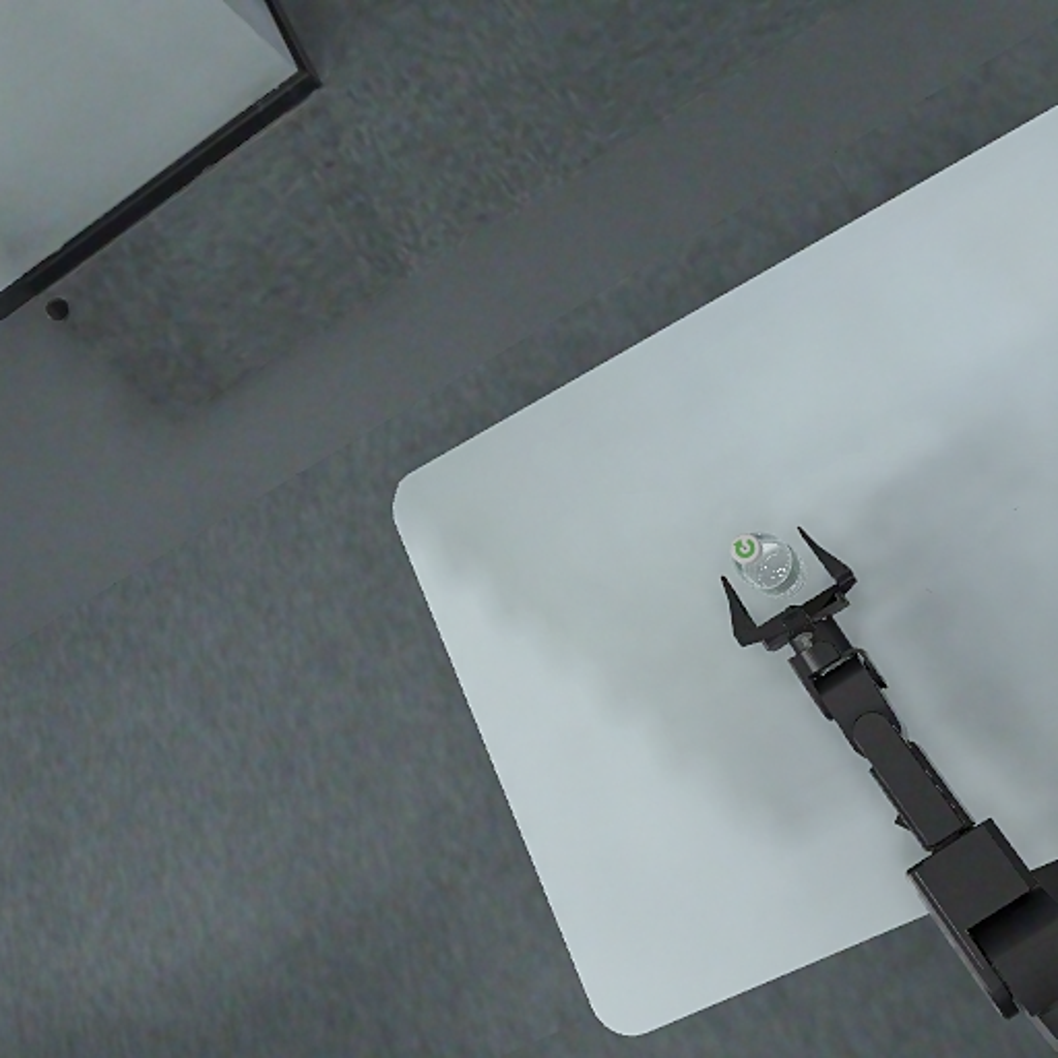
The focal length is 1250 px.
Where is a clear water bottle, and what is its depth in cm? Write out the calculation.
Location: (767, 577)
Opposite edges: (754, 586), (787, 545)
Size in the image = sqrt((787 - 754)^2 + (586 - 545)^2) = 53 px
Real size: about 5.7 cm
Distance from the camera = focal length * real size / size in the image = 1250 * 5.7 / 53 = 134.4 cm
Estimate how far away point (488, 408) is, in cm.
245.9
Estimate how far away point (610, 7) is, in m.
2.499
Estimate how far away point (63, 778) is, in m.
2.688
